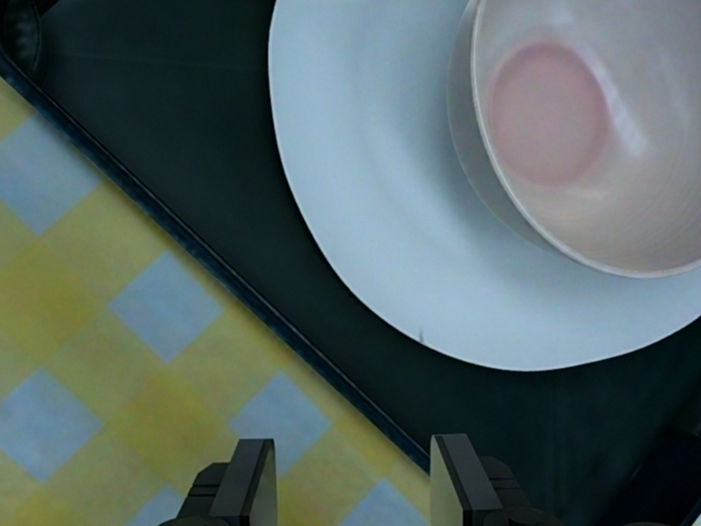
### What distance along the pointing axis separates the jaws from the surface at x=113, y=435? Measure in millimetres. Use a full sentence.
To be level with the surface at x=113, y=435, the gripper must still advance 92 mm.

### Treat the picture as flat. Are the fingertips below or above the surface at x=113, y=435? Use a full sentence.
In the picture, the fingertips are below the surface at x=113, y=435.

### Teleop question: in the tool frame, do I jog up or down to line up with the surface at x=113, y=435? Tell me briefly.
Move down.

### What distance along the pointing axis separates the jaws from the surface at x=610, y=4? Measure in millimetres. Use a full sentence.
To be level with the surface at x=610, y=4, the gripper must still advance 140 mm.

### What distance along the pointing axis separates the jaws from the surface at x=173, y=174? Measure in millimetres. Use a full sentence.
To be level with the surface at x=173, y=174, the gripper must still advance 105 mm.

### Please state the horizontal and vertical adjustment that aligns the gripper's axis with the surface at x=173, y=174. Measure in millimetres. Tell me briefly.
Go 55 mm left and 60 mm up.

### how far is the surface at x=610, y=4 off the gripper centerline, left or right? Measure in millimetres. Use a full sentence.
The side offset from the fingertips to the surface at x=610, y=4 works out to 93 mm right.

